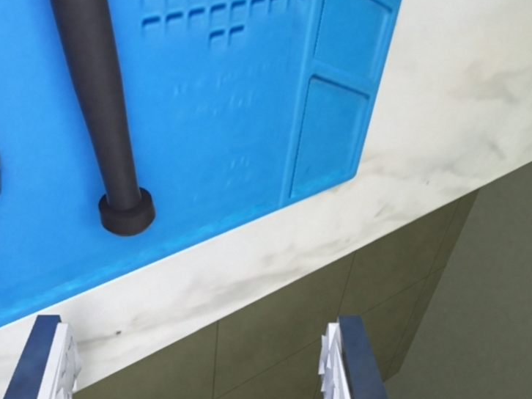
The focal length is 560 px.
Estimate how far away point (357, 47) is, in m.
0.224
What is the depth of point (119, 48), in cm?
16.3
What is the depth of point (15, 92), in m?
0.153
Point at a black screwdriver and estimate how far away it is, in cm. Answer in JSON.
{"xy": [73, 6], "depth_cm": 13.5}
